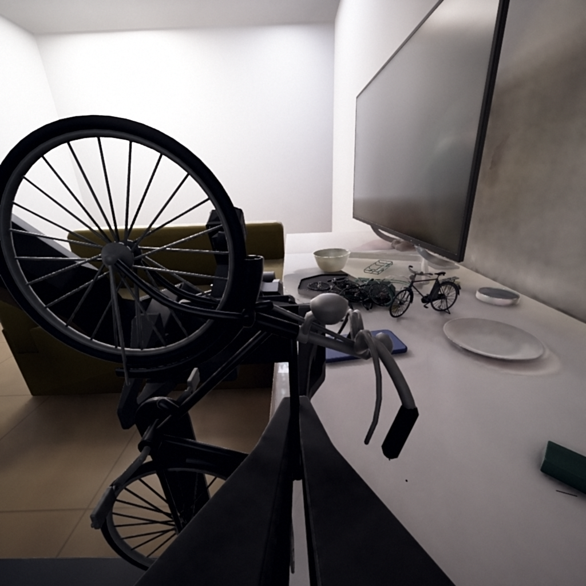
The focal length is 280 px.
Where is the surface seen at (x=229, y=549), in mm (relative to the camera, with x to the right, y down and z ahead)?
(-10, 39, 43)

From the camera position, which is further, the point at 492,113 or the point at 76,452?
the point at 76,452

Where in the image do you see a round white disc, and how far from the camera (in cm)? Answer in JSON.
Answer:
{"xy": [490, 297], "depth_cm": 64.9}

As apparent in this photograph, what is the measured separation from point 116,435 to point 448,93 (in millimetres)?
1693

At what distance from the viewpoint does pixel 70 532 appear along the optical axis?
898mm

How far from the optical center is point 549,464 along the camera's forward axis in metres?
0.270

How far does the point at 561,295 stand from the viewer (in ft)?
1.979

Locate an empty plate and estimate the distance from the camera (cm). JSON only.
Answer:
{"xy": [522, 344], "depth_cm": 48.0}

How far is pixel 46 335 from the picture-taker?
1.377 meters

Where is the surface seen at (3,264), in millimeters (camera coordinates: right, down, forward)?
(-79, -8, 76)

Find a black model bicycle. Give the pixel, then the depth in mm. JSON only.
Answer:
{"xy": [174, 464], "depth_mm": 100}

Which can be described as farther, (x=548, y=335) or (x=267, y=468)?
(x=548, y=335)

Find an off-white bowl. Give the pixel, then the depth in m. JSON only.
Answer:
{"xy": [335, 255], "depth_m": 0.996}

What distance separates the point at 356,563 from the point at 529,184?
35.43 inches

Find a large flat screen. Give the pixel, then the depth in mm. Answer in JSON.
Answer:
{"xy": [399, 131], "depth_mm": 886}

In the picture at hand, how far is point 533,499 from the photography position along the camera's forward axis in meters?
0.255

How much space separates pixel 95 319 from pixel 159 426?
0.426m

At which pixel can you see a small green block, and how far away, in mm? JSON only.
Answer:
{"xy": [570, 460], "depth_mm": 269}

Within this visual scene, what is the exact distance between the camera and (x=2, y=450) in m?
1.198

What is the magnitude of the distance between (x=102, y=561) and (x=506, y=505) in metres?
0.838

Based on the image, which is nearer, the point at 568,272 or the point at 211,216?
the point at 211,216

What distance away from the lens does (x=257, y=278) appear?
0.078 meters

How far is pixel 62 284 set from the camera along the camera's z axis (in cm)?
36.1
